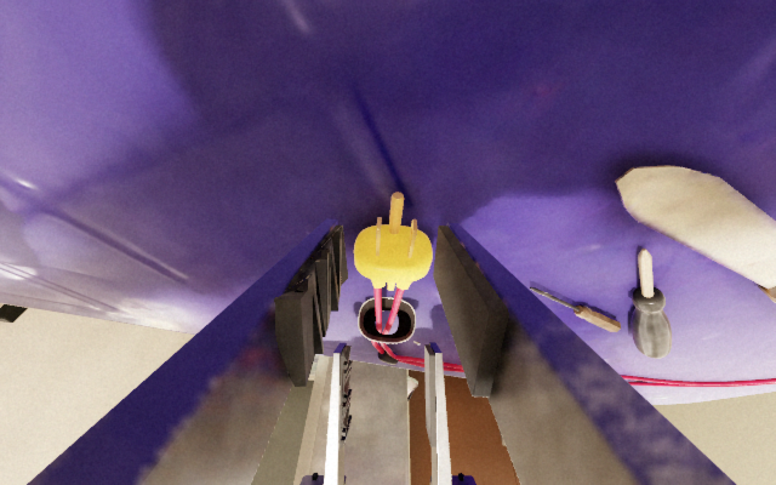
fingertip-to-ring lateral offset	Right: 0.4 inches
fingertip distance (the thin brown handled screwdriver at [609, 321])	6.6 inches
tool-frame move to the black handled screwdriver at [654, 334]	Right: 6.3 inches, down: 2.9 inches, forward: 1.8 inches
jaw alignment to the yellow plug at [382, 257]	Left: 0.1 inches, down: 0.3 inches
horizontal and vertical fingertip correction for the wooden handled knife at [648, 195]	Right: 3.6 inches, up: 0.7 inches
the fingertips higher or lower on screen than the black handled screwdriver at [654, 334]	Higher
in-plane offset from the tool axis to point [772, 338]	Right: 11.4 inches, down: 4.0 inches
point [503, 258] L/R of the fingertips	Right
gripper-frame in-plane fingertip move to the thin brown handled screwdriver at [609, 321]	Right: 5.5 inches, down: 2.8 inches
